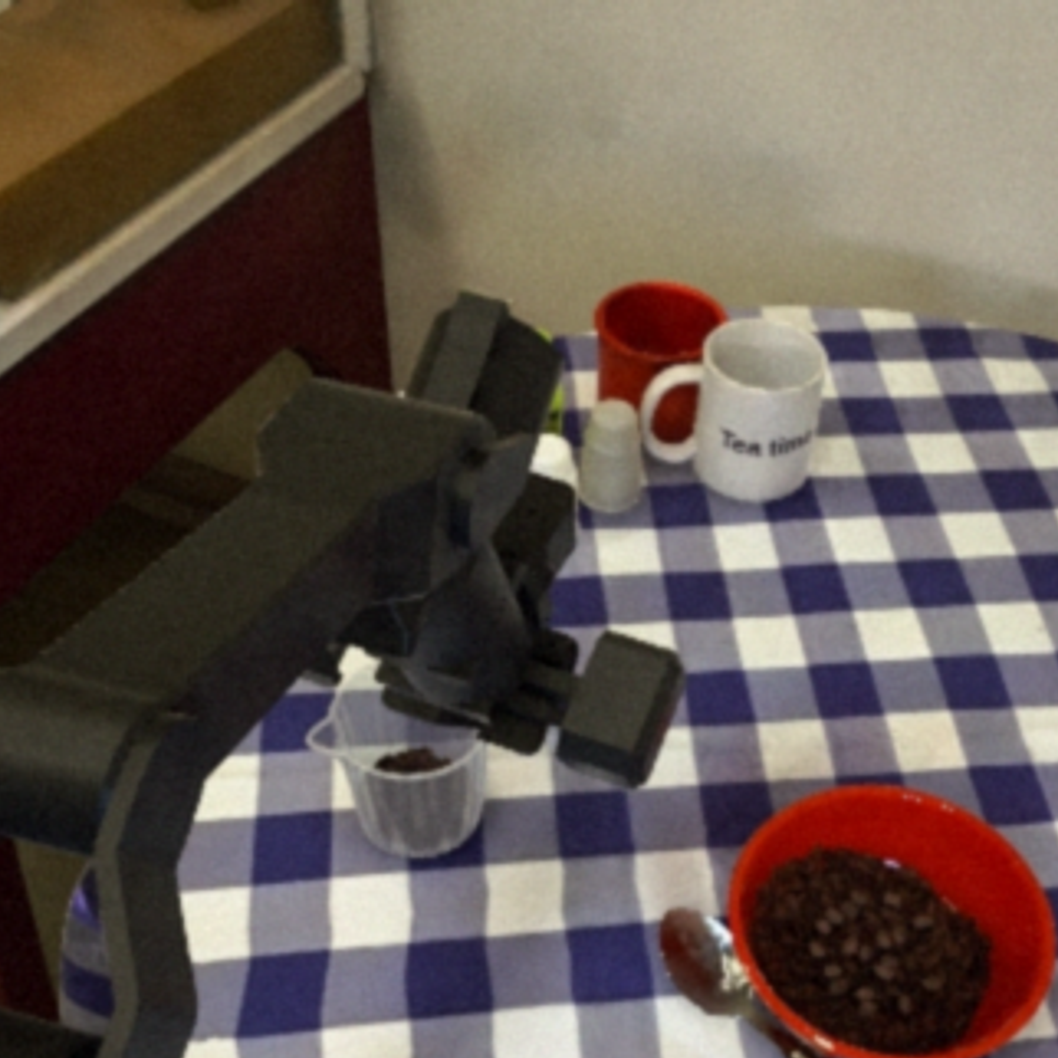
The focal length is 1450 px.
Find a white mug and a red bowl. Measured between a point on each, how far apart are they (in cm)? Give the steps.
White mug: pixel (763, 464), depth ≈ 97.6 cm
Red bowl: pixel (862, 819), depth ≈ 77.8 cm
Difference across the image ≈ 22.0 cm
Depth difference = 97.6 - 77.8 = 19.8 cm
Distance = √(difference across the image² + depth difference²) = √(22.0² + 19.8²) = 29.6 cm
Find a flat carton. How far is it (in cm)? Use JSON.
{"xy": [41, 83], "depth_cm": 116.5}
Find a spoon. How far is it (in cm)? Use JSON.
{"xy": [691, 970], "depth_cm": 74.6}
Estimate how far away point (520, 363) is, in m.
0.57
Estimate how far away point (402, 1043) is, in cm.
71.5
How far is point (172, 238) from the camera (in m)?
1.21
